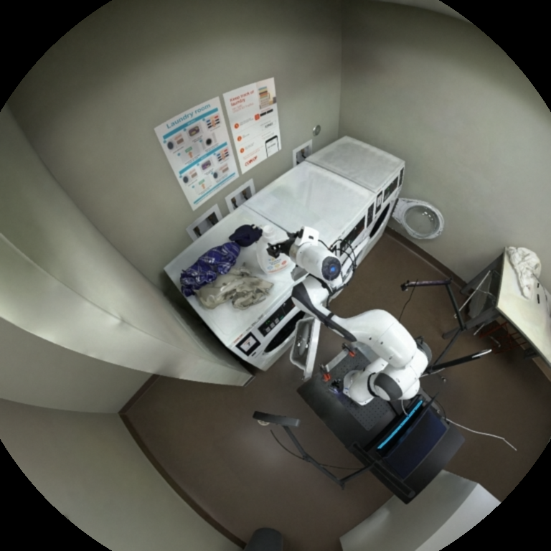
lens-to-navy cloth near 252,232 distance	119.2 centimeters
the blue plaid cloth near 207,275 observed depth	102.0 centimeters
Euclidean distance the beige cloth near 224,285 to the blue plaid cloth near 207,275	9.7 centimeters
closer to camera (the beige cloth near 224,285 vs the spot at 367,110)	The beige cloth near 224,285
